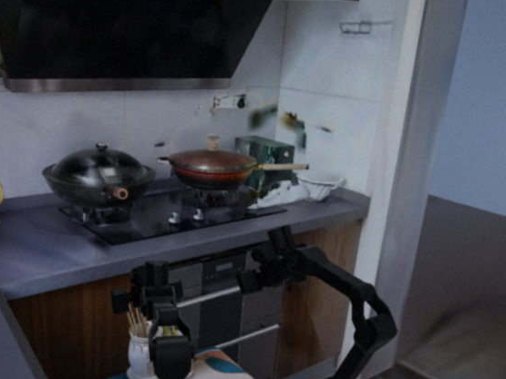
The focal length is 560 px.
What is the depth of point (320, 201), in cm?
231.9
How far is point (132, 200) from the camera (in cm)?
187.2
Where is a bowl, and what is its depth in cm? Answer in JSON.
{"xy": [315, 186], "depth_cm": 227.4}
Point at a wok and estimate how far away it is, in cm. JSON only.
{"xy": [119, 171], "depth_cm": 181.4}
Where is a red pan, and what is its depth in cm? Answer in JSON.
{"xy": [187, 165], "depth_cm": 205.6}
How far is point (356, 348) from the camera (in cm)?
124.6
